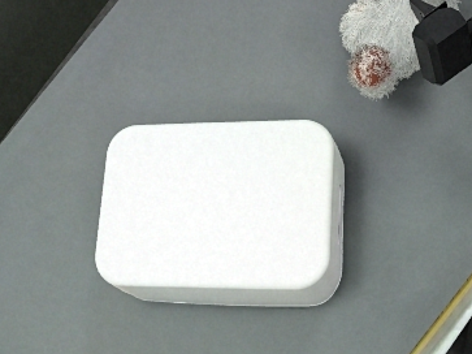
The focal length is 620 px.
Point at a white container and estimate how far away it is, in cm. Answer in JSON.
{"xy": [156, 223], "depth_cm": 69.4}
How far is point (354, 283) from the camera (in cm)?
72.9
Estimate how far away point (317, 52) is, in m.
0.80
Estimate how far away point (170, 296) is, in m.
0.72
